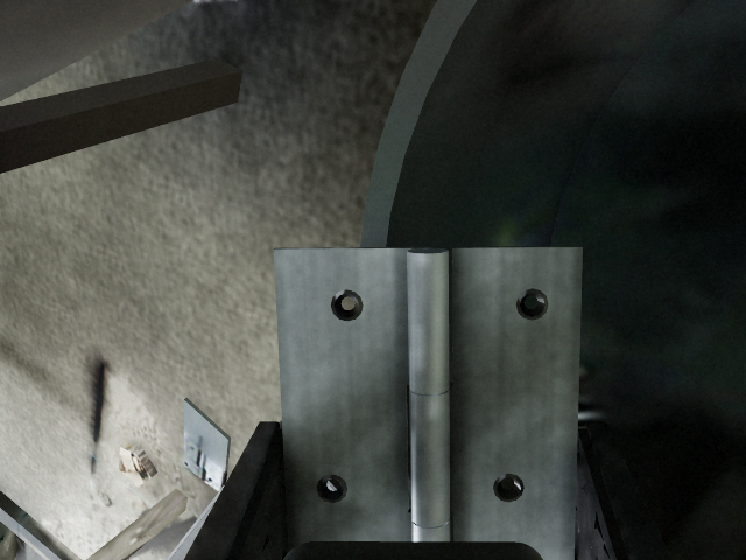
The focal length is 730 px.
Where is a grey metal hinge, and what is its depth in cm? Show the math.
Pixel: (324, 376)
Opposite edges: (281, 403), (577, 403)
Size in the image = 577 - 281 = 296 px
True size ≈ 5.6 cm
Distance = focal length * true size / size in the image = 730 * 5.6 / 296 = 13.8 cm
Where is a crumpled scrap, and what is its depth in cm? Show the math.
Pixel: (136, 464)
Opposite edges: (120, 448), (150, 478)
Size in the image = sqrt((150 - 120)^2 + (478 - 448)^2) = 42 px
True size ≈ 6.0 cm
Distance = focal length * true size / size in the image = 730 * 6.0 / 42 = 104.3 cm
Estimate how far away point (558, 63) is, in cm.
19.0
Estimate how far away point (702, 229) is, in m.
0.21
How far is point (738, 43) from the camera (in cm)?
18.6
